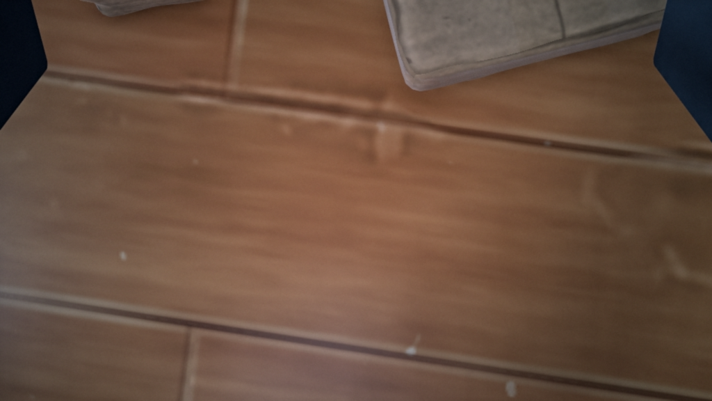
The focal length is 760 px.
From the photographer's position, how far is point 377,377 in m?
0.501

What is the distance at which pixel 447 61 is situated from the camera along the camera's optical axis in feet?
1.253

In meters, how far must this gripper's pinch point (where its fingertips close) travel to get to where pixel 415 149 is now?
0.388

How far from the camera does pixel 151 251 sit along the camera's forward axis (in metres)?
0.504

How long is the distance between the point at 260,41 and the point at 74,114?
133 mm

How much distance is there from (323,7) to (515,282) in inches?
8.55

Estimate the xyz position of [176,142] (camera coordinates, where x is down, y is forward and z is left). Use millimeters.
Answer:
(-38, 498, 118)

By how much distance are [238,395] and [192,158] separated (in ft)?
0.529

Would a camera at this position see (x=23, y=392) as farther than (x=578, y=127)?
Yes

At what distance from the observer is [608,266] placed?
1.601 feet

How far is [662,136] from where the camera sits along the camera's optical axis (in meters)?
0.481

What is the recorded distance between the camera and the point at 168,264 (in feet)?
1.653

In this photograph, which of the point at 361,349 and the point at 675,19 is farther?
the point at 361,349

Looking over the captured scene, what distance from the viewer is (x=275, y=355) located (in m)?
0.504

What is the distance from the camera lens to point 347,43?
48.8cm

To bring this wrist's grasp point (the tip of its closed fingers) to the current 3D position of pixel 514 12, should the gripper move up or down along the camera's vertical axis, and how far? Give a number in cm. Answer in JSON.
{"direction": "up", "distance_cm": 6.0}

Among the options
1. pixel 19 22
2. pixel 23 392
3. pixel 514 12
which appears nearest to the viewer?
pixel 19 22

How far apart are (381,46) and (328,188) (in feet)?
0.319

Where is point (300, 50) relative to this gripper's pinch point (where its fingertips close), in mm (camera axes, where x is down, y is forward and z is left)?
(-64, 386, 35)

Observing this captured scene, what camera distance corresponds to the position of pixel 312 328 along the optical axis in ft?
1.645

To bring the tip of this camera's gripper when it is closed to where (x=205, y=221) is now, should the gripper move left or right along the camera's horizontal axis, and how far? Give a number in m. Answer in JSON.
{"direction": "left", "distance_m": 0.099}

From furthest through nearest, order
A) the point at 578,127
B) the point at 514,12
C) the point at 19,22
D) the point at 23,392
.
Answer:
1. the point at 23,392
2. the point at 578,127
3. the point at 514,12
4. the point at 19,22

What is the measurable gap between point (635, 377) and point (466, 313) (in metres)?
0.117

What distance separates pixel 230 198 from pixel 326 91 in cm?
9.4

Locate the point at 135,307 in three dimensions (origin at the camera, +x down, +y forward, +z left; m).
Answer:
(0.072, 0.507, 0.148)

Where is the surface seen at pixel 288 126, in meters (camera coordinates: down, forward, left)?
(-0.048, 0.494, 0.044)

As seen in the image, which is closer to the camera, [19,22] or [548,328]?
[19,22]
